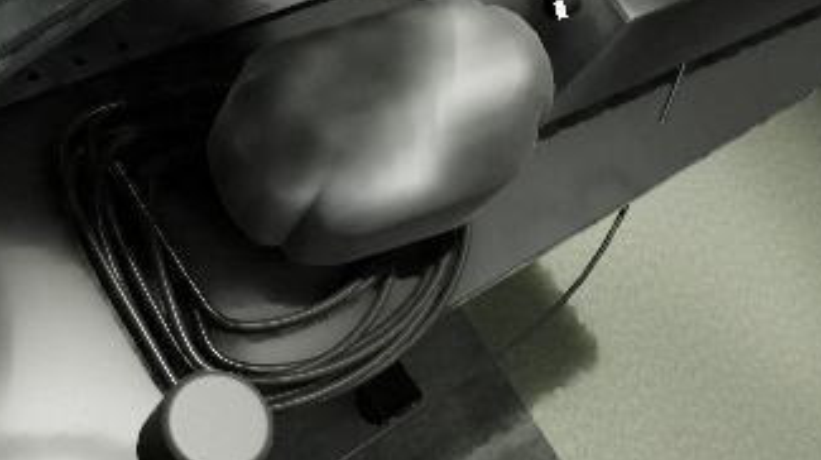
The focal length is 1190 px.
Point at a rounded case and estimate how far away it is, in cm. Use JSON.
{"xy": [395, 170], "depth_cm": 54.8}
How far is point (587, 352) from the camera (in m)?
1.866
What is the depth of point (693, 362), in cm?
196.8
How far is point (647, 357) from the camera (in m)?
1.924
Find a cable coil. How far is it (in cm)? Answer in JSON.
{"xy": [322, 370], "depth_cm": 57.2}
